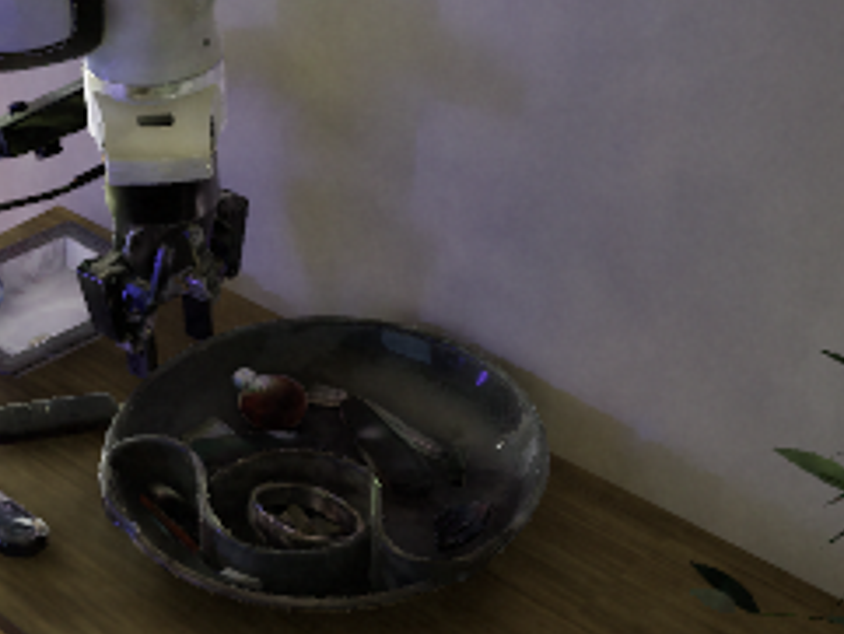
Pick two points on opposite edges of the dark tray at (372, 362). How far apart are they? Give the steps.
Real size ≈ 27.6 cm
Edges: (101, 464), (548, 464)
Size in the image = 548 - 101 = 447 px
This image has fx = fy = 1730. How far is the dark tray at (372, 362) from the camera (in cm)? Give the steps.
Distance from the camera = focal length × real size / size in the image = 1730 × 27.6 / 447 = 106.8 cm
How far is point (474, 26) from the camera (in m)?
1.023
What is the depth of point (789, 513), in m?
1.019
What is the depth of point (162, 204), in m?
1.098
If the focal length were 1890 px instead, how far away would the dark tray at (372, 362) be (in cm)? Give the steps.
Distance from the camera = focal length × real size / size in the image = 1890 × 27.6 / 447 = 116.7 cm
